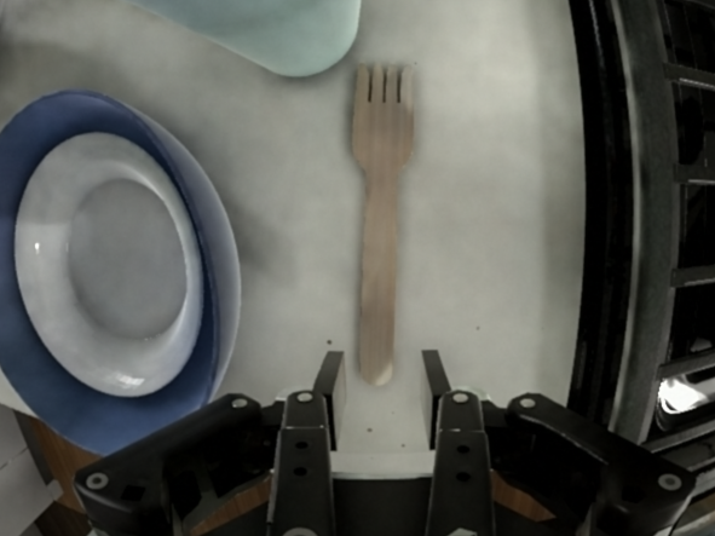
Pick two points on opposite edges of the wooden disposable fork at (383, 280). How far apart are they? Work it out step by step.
Physical size ≈ 14.0 cm
Edge pixels: (383, 102), (383, 383)
Size in the image = 383 − 102 = 281 px
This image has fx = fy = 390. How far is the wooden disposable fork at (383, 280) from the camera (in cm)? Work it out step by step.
Distance from the camera = focal length × physical size ÷ size in the image = 390 × 14.0 ÷ 281 = 19.4 cm
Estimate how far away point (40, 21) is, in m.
0.17
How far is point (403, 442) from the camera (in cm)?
19.9
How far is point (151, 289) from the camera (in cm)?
18.3
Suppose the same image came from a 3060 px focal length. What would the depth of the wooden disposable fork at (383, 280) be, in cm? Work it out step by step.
Distance from the camera = focal length × physical size ÷ size in the image = 3060 × 14.0 ÷ 281 = 152.5 cm
